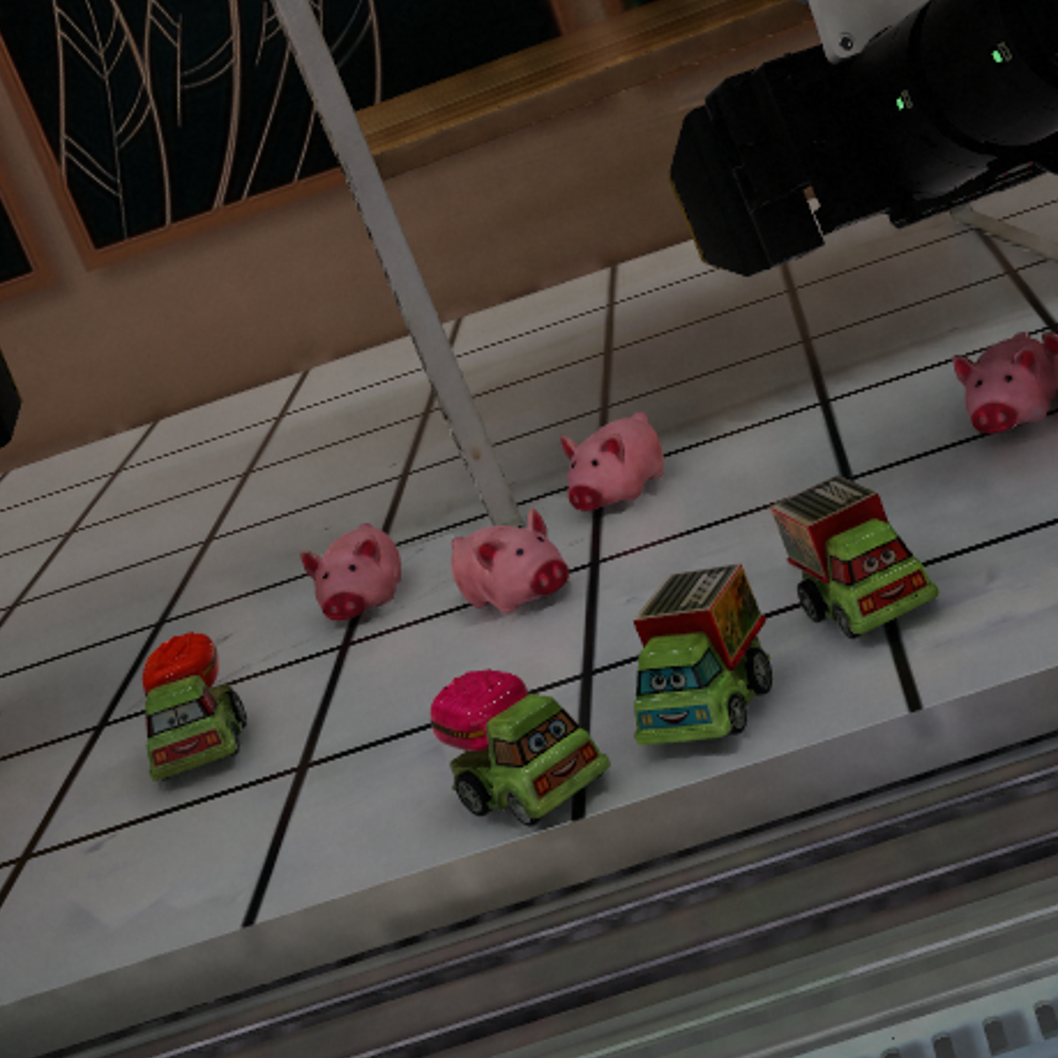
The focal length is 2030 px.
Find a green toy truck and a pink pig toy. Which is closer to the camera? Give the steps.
Green toy truck: pixel (699, 630), depth ≈ 58.9 cm
Pink pig toy: pixel (482, 577), depth ≈ 73.7 cm
Depths: 58.9 < 73.7
Closer: green toy truck
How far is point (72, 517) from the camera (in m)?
1.094
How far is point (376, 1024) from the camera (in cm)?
50.7
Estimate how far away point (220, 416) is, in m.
1.207
